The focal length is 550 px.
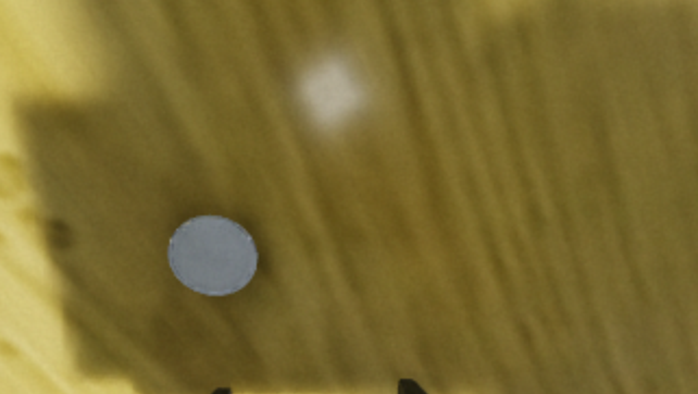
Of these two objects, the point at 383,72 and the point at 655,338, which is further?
the point at 655,338

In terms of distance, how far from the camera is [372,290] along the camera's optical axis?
0.126m

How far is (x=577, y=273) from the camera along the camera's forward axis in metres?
0.127

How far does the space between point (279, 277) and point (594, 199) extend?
70 mm

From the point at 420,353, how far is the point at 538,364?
29 millimetres

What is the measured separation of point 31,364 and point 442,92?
11.8cm

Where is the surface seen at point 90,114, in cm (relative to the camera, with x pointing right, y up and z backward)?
(-5.2, 1.6, -10.7)

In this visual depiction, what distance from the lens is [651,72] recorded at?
0.110 metres

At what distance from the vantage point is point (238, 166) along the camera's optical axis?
0.370 ft

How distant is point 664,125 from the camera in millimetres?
115

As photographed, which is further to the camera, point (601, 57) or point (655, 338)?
point (655, 338)

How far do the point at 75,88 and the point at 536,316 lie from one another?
112mm

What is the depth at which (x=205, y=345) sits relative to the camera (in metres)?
0.130

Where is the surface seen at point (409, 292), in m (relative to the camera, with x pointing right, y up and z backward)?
(0.014, -0.022, -0.127)

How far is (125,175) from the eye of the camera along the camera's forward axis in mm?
112

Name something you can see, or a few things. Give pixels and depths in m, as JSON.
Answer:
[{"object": "round grey disc", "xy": [194, 251], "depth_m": 0.117}]

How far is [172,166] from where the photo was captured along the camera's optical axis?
112 mm
